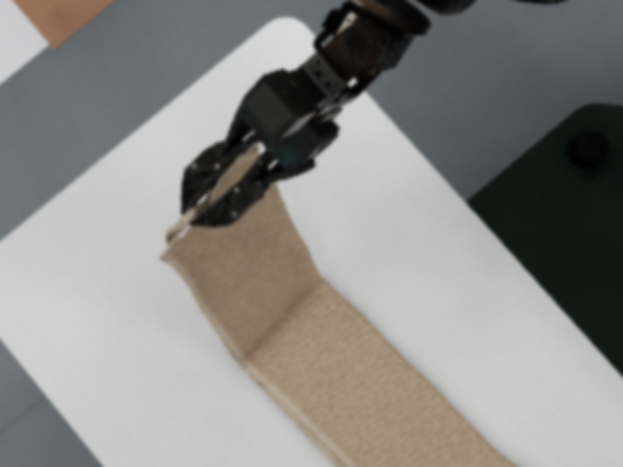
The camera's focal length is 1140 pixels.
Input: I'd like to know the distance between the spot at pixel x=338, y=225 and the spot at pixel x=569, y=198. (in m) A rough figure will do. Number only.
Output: 0.7
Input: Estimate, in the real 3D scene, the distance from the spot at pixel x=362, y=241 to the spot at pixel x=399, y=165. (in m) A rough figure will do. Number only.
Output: 0.1
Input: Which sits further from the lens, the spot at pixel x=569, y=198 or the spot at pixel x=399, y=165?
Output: spot at pixel x=569, y=198
